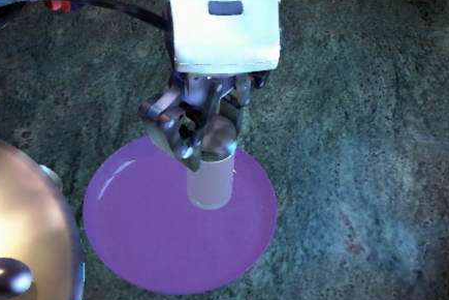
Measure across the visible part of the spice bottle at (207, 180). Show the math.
Real size ≈ 4.2 cm
Edges: (186, 180), (233, 180)
Size in the image = 233 − 186 = 47 px
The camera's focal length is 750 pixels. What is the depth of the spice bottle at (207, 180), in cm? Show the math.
Distance = focal length × real size / size in the image = 750 × 4.2 / 47 = 67.0 cm
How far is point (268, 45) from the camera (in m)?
0.444
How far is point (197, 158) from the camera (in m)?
0.623
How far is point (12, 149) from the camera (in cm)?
35.6
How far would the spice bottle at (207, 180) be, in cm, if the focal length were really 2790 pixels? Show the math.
Distance = focal length × real size / size in the image = 2790 × 4.2 / 47 = 249.3 cm
